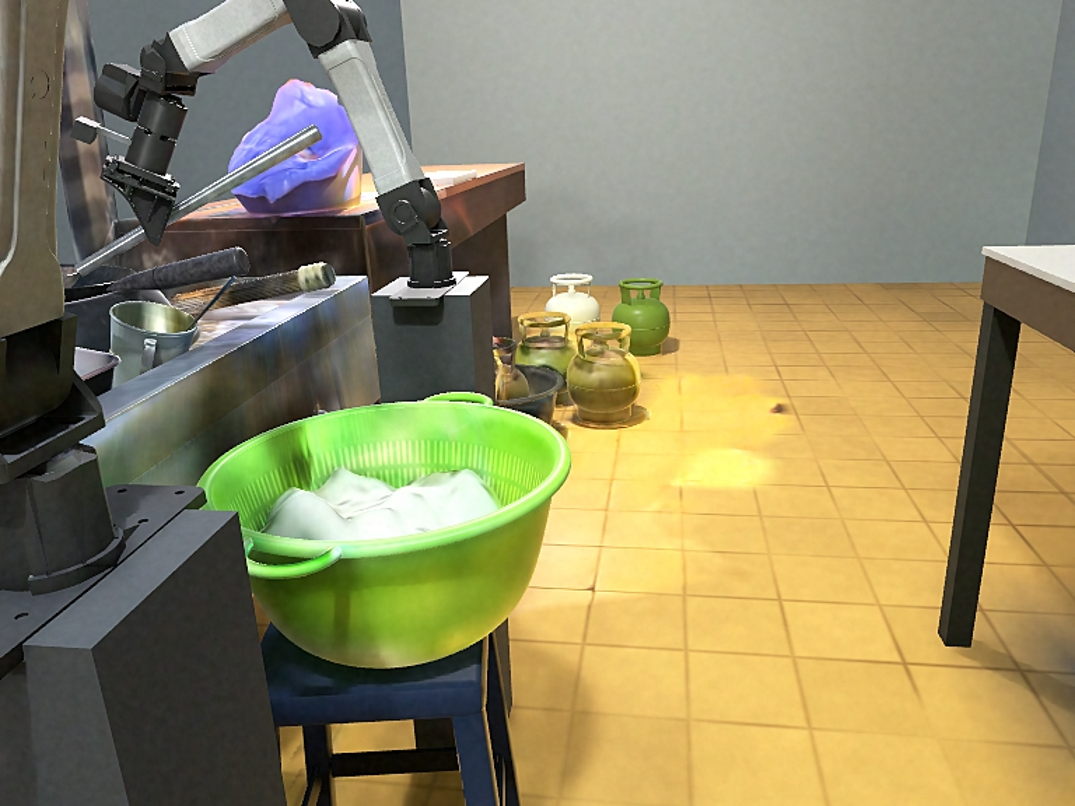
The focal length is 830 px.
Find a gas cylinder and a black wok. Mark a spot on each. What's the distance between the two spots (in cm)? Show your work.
Gas cylinder: at (598, 384), depth: about 279.8 cm
Black wok: at (212, 266), depth: about 112.3 cm
Offset in the image plane: about 65.7 cm
Depth offset = 279.8 - 112.3 = 167.5 cm
Straight-line distance = sqrt(offset in the image plane^2 + depth offset^2) = sqrt(65.7^2 + 167.5^2) = 179.9 cm
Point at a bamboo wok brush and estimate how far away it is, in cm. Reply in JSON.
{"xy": [249, 293], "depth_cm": 137.3}
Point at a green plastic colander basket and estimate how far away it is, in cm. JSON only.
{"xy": [452, 584], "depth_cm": 72.3}
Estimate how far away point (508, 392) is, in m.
2.642
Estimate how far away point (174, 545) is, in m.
0.467
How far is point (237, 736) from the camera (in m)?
0.508
